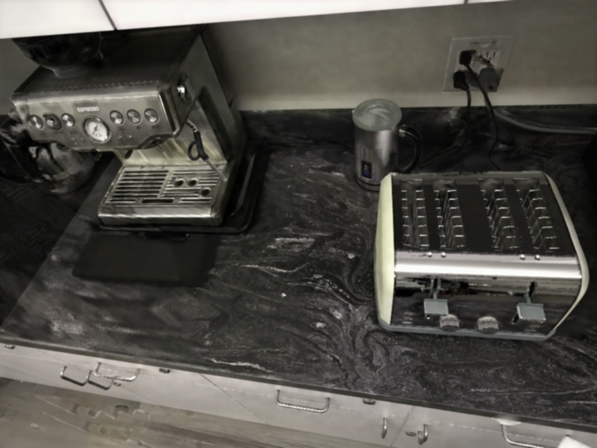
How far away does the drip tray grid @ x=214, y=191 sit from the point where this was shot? 80.3 cm
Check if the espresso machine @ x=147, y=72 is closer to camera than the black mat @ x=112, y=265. yep
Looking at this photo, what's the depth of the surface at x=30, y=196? 99.8 cm
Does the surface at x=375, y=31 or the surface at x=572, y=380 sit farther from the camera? the surface at x=375, y=31
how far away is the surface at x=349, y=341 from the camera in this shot 63.3 cm
